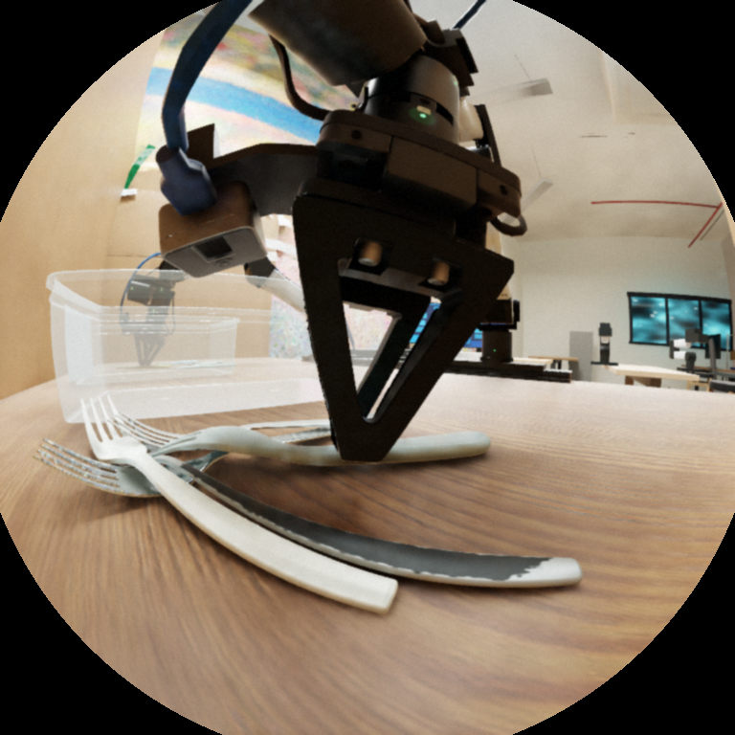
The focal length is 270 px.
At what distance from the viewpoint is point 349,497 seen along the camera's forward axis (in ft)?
0.281

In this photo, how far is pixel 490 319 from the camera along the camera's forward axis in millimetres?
462

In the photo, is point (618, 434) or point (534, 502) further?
point (618, 434)

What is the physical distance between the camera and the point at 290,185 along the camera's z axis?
3.65 inches

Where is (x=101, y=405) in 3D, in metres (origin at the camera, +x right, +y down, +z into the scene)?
(-0.144, 0.021, 0.097)

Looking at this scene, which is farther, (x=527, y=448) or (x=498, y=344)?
(x=498, y=344)

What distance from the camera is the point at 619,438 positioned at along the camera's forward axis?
113 millimetres

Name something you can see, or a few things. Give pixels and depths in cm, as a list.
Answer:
- white plastic fork (251, 544): 5.0 cm

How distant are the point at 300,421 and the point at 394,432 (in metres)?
0.077

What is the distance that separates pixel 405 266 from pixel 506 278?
1.31 inches

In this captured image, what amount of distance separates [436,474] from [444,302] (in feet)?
0.220

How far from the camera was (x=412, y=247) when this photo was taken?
0.067 m

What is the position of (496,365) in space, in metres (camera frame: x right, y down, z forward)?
(0.238, -0.004, 0.466)

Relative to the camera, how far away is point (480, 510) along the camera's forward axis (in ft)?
0.242

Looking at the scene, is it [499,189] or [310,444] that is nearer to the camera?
[499,189]

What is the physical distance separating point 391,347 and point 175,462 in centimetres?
10.6

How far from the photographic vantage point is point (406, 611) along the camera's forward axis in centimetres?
3.8

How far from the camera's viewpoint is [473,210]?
0.072 meters
